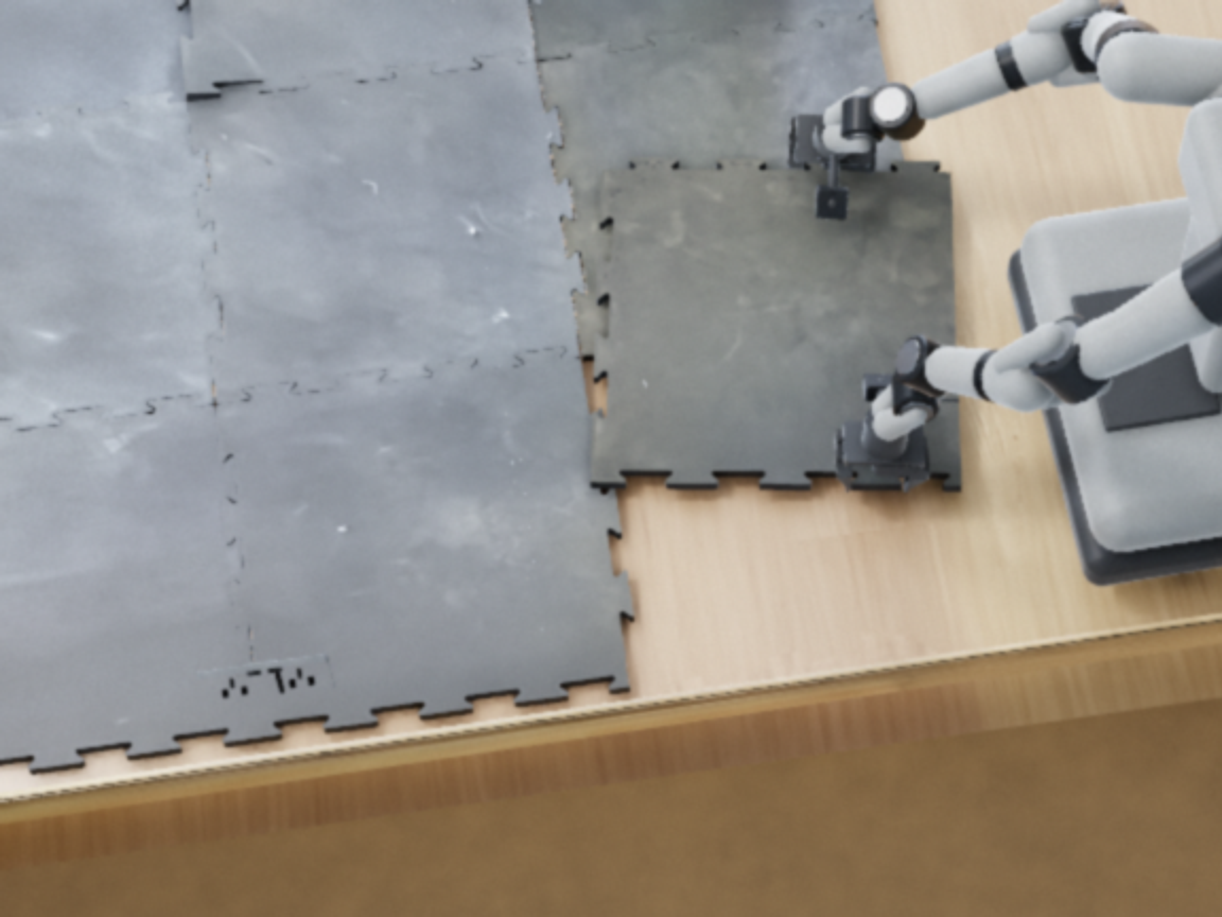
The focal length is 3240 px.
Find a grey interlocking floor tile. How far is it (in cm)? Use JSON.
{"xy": [374, 232], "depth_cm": 435.5}
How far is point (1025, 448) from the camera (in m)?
4.24
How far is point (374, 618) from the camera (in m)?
4.08
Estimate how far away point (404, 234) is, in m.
4.36
